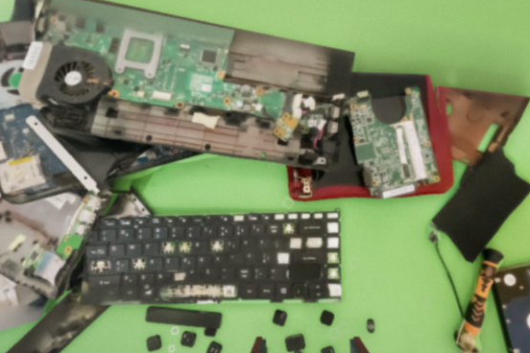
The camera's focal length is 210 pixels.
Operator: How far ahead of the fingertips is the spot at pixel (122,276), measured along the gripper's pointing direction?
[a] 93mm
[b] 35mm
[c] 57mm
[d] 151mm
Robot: [a] 93mm
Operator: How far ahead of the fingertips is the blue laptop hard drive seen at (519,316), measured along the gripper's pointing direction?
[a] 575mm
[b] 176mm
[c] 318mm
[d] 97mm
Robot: [d] 97mm
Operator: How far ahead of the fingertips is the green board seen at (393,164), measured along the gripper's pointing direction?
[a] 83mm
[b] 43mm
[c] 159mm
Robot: [a] 83mm
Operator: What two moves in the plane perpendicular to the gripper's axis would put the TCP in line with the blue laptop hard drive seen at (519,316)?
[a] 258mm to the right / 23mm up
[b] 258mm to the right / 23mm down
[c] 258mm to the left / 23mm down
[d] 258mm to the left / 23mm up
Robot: [b] 258mm to the right / 23mm down
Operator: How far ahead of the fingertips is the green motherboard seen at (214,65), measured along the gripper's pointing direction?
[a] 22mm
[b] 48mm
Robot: [b] 48mm
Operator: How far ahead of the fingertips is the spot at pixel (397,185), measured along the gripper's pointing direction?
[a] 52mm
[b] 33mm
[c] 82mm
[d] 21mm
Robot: [c] 82mm
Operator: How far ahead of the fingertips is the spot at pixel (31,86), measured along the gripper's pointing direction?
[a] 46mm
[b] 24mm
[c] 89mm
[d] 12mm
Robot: [b] 24mm
